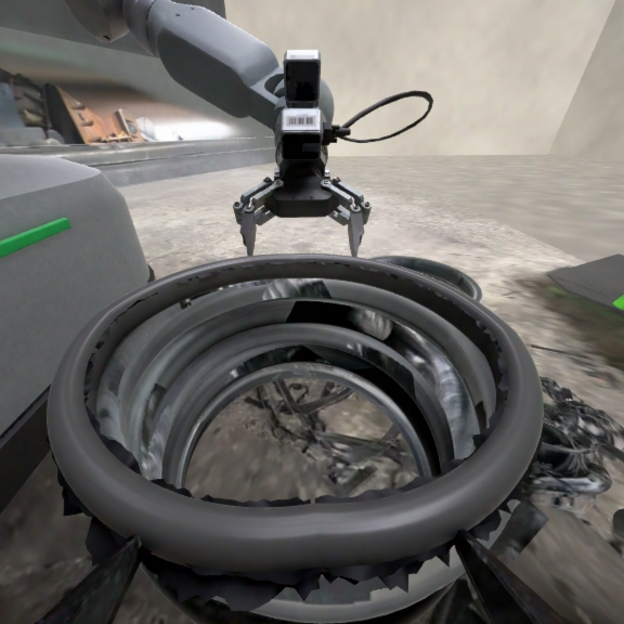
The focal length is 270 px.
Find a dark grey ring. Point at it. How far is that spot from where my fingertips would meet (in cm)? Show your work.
Where the fingertips would meet: pixel (300, 504), depth ~ 10.1 cm
Dark grey ring: pixel (310, 546), depth ~ 8.1 cm
Forward = object depth - fingertip depth = 8.1 - 10.1 = -2.0 cm
Right of the fingertips ~ 0.3 cm
Down from the fingertips ~ -0.2 cm
Distance = sqrt(forward**2 + right**2 + down**2) = sqrt((-2.0)**2 + 0.3**2 + (-0.2)**2) = 2.0 cm
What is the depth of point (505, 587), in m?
0.07
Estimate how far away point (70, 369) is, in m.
0.14
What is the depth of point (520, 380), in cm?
13.3
